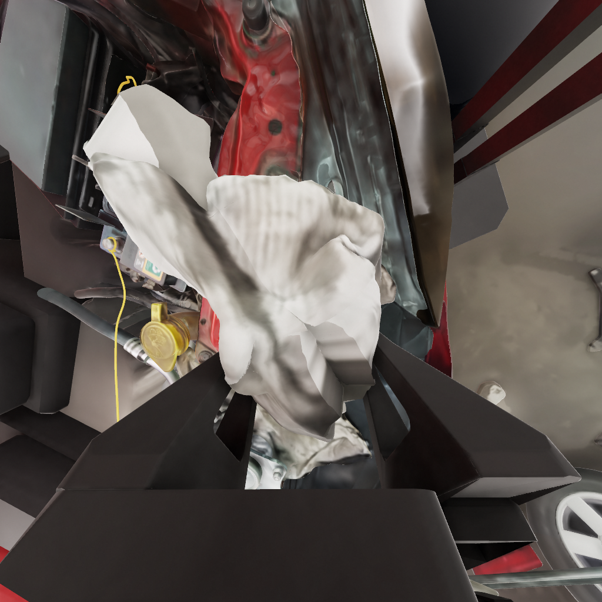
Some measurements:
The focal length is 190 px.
Can you tell how much farther the camera is from the hose seen at (86, 314) than from point (187, 146)?
The hose seen at (86, 314) sits deeper in the scene than point (187, 146), by 0.316 m.

Can you tell how much farther the camera is from the long curved grey tube seen at (106, 293) than from the black box seen at (105, 53)?
The long curved grey tube seen at (106, 293) sits deeper in the scene than the black box seen at (105, 53), by 0.098 m.

Can you tell how much farther the camera is from point (259, 7) than from the white dirty rag seen at (276, 256)?
Point (259, 7) sits deeper in the scene than the white dirty rag seen at (276, 256), by 0.103 m.

How much depth separates point (255, 268) from the yellow washer cap seen at (169, 363)?
The depth gap between point (255, 268) and the farther yellow washer cap seen at (169, 363) is 0.188 m.

Looking at this photo, what's the depth of point (220, 405)?
Looking through the camera, point (220, 405) is about 0.060 m away.

